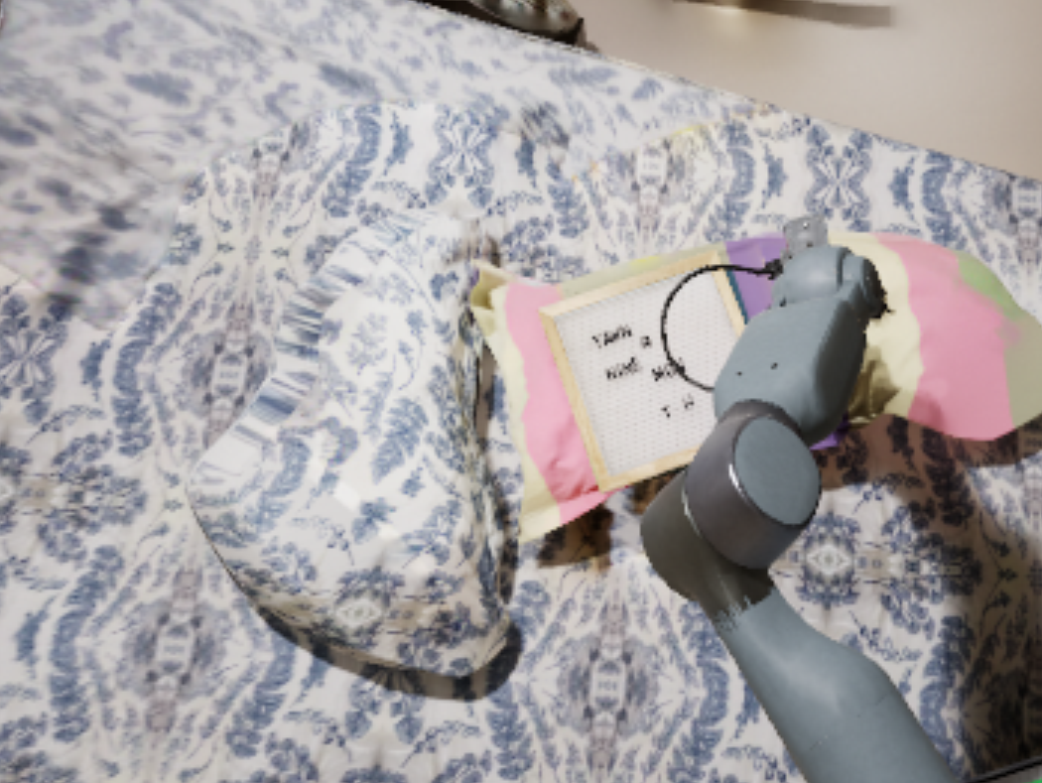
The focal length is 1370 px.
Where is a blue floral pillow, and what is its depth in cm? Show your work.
Pixel: (367, 430)
Opposite edges: (332, 253), (352, 657)
Apparent size = sqrt((352 - 332)^2 + (657 - 253)^2) = 404 px
Actual size ≈ 47.7 cm
Depth = focal length * actual size / apparent size = 1370 * 47.7 / 404 = 161.8 cm
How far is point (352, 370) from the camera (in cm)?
157.9
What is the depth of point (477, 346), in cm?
170.4
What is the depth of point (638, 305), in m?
1.651
